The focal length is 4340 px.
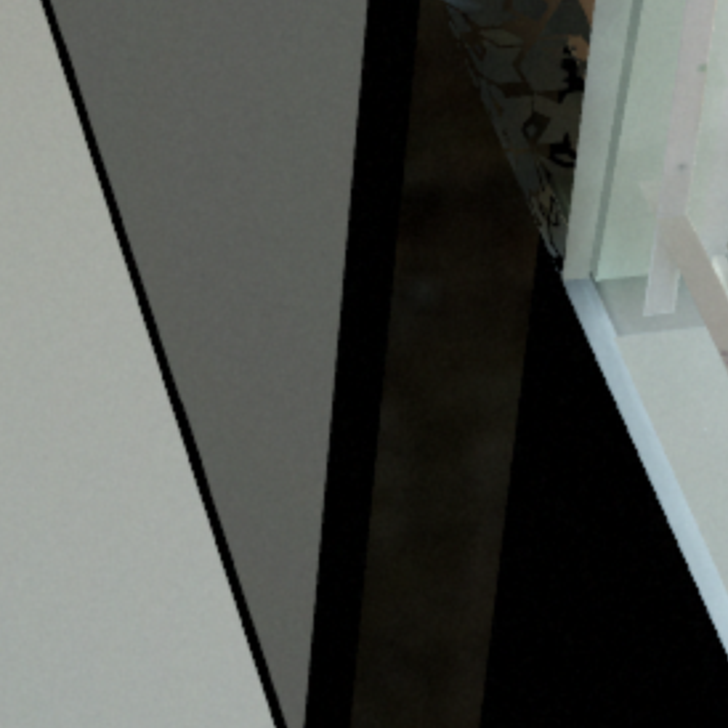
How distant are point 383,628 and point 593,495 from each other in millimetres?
424

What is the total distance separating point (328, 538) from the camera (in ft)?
13.876

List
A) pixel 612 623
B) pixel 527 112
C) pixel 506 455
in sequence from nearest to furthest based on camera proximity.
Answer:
1. pixel 527 112
2. pixel 612 623
3. pixel 506 455

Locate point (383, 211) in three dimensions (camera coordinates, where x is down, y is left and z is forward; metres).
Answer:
(-0.136, -0.018, 3.873)

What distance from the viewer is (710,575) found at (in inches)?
123.42

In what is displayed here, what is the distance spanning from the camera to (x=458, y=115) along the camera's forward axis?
376.3 cm

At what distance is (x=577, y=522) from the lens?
3849 millimetres

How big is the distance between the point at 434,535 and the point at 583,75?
57.7 centimetres

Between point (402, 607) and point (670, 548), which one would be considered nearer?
point (670, 548)

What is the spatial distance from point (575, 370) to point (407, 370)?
0.198m

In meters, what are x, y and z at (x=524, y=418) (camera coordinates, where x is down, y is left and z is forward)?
(0.050, -0.148, 3.986)

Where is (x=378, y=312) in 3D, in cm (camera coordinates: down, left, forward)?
(-4.7, -1.3, 393.3)

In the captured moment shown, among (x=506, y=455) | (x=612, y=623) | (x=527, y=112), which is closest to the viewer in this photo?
(x=527, y=112)

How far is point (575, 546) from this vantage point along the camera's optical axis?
12.683ft

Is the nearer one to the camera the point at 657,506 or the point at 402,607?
the point at 657,506

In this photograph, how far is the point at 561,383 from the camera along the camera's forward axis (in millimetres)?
3853

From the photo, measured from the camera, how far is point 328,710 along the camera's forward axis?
14.144ft

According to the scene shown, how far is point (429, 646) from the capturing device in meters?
4.181

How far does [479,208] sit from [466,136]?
8.4cm

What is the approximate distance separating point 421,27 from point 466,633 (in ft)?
2.414

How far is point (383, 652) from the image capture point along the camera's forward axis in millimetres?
4169

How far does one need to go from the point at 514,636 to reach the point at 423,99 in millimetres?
612
